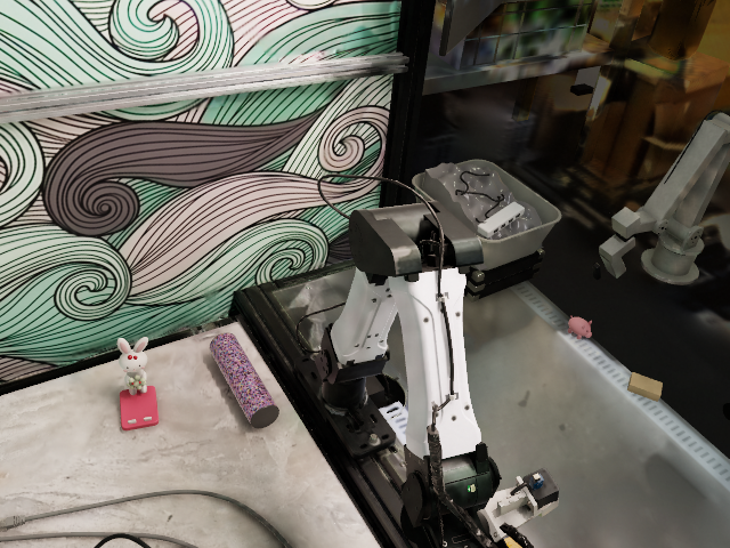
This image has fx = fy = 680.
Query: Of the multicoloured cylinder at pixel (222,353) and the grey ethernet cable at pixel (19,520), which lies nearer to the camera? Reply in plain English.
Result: Between the multicoloured cylinder at pixel (222,353) and the grey ethernet cable at pixel (19,520), the one more in the foreground is the grey ethernet cable.
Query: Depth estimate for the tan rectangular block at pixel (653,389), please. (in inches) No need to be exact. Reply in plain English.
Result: The tan rectangular block at pixel (653,389) has a depth from the camera of 42 inches.
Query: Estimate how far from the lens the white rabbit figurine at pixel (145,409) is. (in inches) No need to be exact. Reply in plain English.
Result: The depth of the white rabbit figurine at pixel (145,409) is 38 inches.
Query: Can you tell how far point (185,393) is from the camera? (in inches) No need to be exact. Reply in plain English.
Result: From the lens, point (185,393) is about 40 inches away.
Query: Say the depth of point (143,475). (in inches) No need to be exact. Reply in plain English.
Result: Point (143,475) appears at a camera distance of 35 inches.
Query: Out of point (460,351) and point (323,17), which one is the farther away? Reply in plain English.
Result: Of point (460,351) and point (323,17), the one sitting further away is point (323,17).
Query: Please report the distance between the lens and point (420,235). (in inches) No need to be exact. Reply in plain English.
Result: In camera coordinates, point (420,235) has a depth of 27 inches.
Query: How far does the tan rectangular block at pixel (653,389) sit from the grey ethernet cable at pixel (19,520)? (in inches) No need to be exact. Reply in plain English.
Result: Between the grey ethernet cable at pixel (19,520) and the tan rectangular block at pixel (653,389), the distance is 36 inches.
